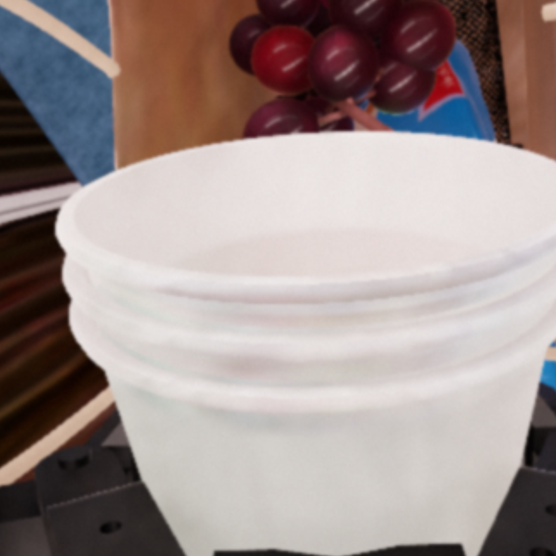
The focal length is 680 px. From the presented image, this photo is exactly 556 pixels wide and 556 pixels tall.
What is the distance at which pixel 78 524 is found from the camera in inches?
3.31

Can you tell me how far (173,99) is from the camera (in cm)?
19.0

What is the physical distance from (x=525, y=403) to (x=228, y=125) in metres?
0.163

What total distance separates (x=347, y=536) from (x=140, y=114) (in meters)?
0.122

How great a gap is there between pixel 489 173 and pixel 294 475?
0.066 meters

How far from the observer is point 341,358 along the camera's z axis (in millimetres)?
71

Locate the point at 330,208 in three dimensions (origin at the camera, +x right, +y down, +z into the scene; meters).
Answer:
(0.011, -0.014, 0.140)

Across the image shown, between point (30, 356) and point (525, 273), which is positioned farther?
point (30, 356)

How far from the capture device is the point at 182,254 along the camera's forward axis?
13.0cm

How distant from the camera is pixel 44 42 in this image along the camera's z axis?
0.414 metres

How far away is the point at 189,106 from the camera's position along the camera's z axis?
0.657ft

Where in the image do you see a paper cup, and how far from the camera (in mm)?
(322, 349), 71 mm

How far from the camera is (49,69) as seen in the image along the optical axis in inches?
16.43

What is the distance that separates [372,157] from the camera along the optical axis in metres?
0.135

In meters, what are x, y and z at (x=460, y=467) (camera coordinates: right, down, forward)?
(0.023, 0.024, 0.087)

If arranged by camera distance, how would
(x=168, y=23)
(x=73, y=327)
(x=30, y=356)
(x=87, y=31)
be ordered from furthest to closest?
(x=30, y=356), (x=87, y=31), (x=168, y=23), (x=73, y=327)

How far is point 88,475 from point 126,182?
0.048 meters

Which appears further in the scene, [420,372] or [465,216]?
[465,216]

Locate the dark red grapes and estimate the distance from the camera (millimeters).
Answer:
(328,44), 182 millimeters
